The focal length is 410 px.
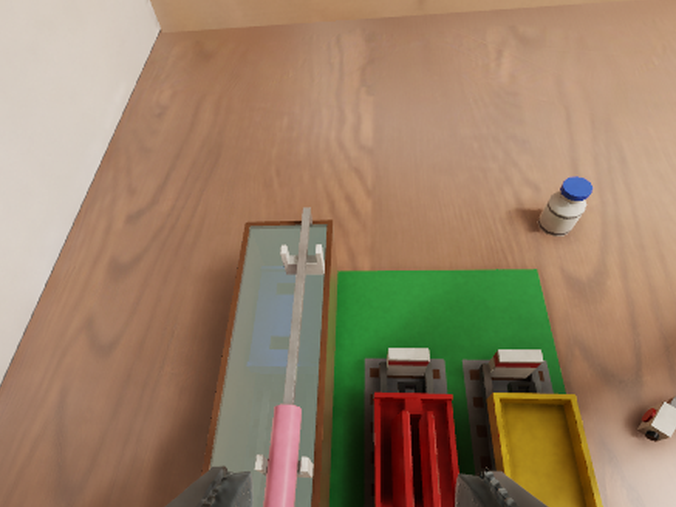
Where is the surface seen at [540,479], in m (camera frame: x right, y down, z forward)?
(0.135, 0.156, 0.260)

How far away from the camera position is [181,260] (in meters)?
0.443

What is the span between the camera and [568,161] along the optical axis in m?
0.499

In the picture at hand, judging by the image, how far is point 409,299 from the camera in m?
0.393

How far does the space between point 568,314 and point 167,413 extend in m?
0.376

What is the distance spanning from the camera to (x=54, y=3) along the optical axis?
493 mm

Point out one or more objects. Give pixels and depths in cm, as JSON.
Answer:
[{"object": "small white block", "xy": [653, 421], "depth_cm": 30.3}, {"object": "container", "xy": [556, 209], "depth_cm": 41.5}, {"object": "red wagon", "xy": [401, 455], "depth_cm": 25.1}, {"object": "pink rod", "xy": [285, 413], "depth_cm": 22.5}]

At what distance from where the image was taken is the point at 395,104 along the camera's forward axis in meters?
0.580

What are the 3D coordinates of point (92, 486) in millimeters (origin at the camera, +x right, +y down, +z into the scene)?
(-209, 198, 302)

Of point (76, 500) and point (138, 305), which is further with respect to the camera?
point (138, 305)

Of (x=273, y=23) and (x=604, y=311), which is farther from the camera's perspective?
(x=273, y=23)

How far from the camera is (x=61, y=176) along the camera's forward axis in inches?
18.65

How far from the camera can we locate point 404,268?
16.59 inches

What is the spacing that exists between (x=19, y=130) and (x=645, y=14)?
0.812 metres

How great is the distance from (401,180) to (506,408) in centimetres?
28.8

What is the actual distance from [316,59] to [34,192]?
1.384 feet

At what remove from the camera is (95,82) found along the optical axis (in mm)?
552
